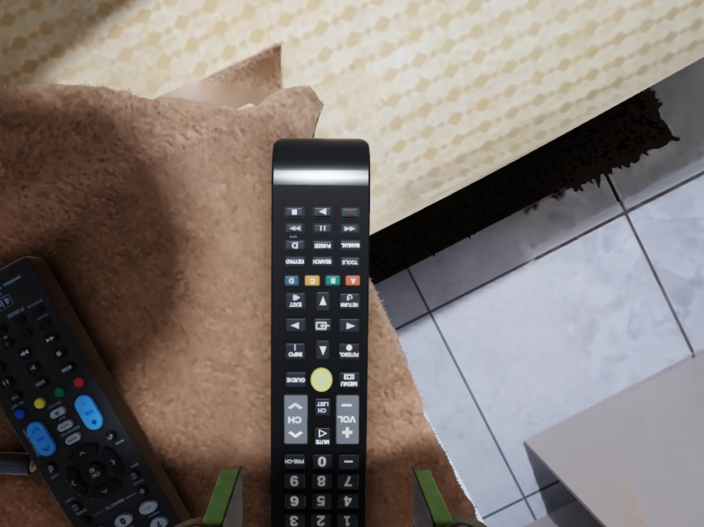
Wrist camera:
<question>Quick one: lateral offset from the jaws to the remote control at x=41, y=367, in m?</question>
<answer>Left: 0.136 metres</answer>
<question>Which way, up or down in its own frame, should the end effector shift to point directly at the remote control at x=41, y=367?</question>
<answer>Up</answer>
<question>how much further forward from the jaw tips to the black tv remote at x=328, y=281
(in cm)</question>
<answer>2.9 centimetres</answer>
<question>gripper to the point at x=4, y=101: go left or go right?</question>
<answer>Left</answer>
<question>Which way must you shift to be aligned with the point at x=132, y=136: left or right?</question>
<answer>Left</answer>
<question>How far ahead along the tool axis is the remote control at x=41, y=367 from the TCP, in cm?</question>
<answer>3.3 centimetres</answer>
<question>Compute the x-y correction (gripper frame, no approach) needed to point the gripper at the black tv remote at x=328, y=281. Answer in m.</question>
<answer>Right: 0.001 metres / up: 0.082 metres</answer>
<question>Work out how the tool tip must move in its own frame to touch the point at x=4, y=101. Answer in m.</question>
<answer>Left: 0.167 metres / up: 0.173 metres / forward: 0.059 metres</answer>
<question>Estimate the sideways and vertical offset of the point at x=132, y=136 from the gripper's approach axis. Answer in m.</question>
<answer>Left: 0.098 metres / up: 0.154 metres</answer>
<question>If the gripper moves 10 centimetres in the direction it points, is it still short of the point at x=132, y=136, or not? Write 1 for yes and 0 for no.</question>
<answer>0</answer>
